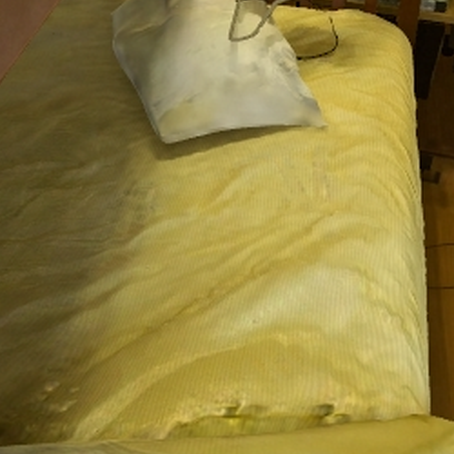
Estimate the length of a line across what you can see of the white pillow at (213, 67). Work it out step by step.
True size ≈ 37.8 cm
Endpoints: (141, 101), (282, 36)
Size in the image = sqrt((282 - 141)^2 + (101 - 36)^2) = 155 px
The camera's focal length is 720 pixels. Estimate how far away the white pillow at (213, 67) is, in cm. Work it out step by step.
Distance from the camera = focal length * true size / size in the image = 720 * 37.8 / 155 = 175.6 cm
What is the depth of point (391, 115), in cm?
182.3
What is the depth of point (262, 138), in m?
1.708
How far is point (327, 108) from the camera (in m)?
1.817
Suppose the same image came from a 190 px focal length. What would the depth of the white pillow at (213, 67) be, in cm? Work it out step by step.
Distance from the camera = focal length * true size / size in the image = 190 * 37.8 / 155 = 46.3 cm
